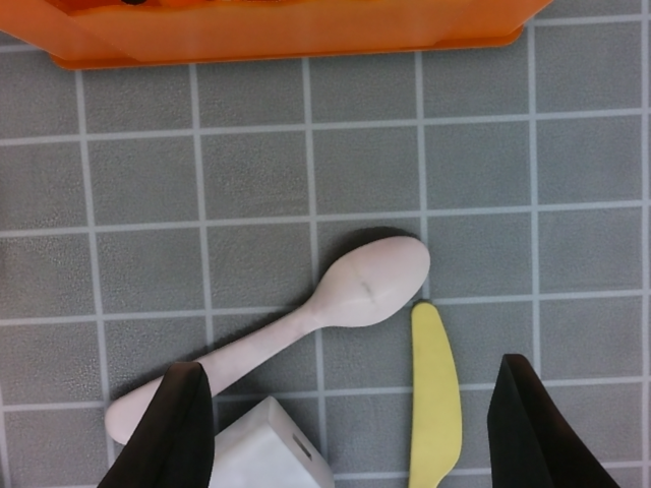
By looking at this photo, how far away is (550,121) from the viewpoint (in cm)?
24.7

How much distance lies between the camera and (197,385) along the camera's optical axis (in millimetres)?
104

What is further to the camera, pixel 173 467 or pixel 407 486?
pixel 407 486

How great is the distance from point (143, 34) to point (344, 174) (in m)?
0.10

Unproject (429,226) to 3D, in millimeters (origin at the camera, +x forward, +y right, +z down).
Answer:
(251, 45, -8)

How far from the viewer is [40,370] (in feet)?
0.84

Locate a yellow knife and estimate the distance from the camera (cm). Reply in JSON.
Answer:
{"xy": [440, 388], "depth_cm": 25.2}

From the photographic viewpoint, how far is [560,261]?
0.25 m

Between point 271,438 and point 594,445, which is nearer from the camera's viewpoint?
point 271,438

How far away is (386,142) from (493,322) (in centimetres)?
9.2

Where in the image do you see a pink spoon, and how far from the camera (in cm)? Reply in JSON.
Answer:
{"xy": [346, 291], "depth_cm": 24.1}

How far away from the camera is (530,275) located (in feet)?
0.83

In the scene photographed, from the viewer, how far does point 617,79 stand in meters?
0.25

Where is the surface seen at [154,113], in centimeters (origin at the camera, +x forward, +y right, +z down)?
(24.7, -7.3, -5.6)

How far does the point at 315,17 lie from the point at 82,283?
151 millimetres

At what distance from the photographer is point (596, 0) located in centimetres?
24.3

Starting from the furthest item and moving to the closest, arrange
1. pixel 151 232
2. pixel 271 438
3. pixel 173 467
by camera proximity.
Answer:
1. pixel 151 232
2. pixel 271 438
3. pixel 173 467

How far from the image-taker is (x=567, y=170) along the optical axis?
0.25 metres

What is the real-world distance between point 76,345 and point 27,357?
0.073 ft
